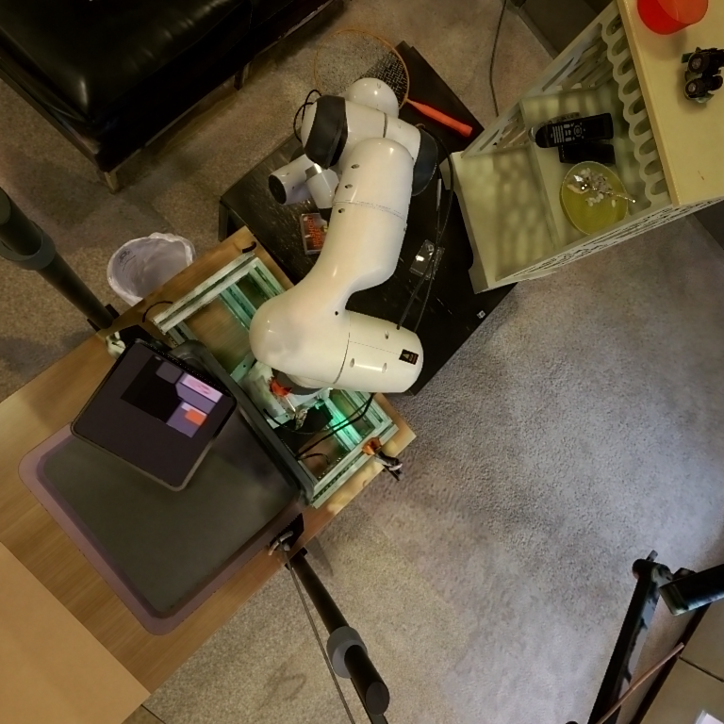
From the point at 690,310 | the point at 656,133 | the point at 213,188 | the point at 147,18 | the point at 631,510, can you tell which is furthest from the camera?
the point at 690,310

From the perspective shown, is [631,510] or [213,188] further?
[631,510]

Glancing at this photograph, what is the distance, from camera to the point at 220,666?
1.70 metres

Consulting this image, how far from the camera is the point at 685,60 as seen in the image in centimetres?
91.2

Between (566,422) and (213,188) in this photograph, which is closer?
(213,188)

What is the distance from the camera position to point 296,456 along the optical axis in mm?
1062

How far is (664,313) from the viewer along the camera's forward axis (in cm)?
230.6

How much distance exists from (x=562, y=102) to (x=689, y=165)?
0.47 meters

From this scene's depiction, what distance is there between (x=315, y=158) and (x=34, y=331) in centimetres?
133.0

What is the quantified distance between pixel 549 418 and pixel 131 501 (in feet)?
5.63

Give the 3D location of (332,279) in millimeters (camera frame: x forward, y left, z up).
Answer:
(700, 40, 112)

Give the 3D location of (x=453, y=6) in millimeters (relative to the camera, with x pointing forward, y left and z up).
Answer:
(2150, -382, 1480)

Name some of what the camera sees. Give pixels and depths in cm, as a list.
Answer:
- metal spoon [577,183]: 126.3 cm
- orange badminton racket [468,129]: 161.6 cm
- toy car [701,68]: 87.9 cm
- black remote control [553,131]: 119.4 cm
- yellow-green bowl [572,209]: 125.7 cm

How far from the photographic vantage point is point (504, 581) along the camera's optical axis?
199.4cm

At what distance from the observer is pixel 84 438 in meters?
0.77

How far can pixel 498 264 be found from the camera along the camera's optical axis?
1547 mm

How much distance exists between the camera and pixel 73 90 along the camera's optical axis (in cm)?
136.6

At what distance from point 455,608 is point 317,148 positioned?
1.75 metres
